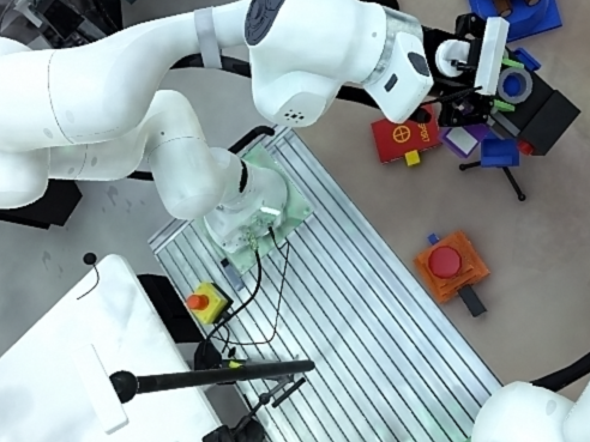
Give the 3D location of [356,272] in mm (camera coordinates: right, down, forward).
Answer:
(139, 114, 1205)

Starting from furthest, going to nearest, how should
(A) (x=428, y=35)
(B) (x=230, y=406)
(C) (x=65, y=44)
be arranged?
(B) (x=230, y=406)
(C) (x=65, y=44)
(A) (x=428, y=35)

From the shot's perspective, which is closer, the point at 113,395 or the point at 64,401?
the point at 113,395

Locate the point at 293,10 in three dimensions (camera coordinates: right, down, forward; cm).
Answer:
(-0.1, -20.4, 52.5)

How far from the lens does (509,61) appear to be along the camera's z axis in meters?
0.671

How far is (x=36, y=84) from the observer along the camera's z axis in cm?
60.5

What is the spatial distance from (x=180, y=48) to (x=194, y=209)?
13.36 inches

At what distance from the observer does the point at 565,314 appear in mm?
895

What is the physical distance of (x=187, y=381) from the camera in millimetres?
710

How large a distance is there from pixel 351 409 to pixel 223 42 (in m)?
0.806

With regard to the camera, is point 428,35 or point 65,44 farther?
point 65,44

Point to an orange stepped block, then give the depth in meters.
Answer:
[450, 267], 0.904 meters

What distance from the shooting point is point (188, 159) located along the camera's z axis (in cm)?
95.9

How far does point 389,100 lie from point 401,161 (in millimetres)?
492

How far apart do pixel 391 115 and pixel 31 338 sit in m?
1.231

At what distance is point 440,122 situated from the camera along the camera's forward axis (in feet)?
2.187

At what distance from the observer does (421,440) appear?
1088mm

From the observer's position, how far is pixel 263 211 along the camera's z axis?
1238 mm
